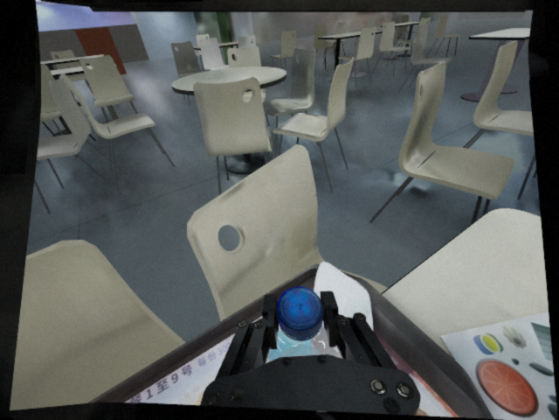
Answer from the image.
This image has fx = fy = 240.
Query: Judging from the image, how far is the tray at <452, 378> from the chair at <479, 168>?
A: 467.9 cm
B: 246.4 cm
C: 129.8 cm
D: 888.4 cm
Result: C
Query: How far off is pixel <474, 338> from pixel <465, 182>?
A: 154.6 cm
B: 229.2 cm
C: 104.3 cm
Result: C
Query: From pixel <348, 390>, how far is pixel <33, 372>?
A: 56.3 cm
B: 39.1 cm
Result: A
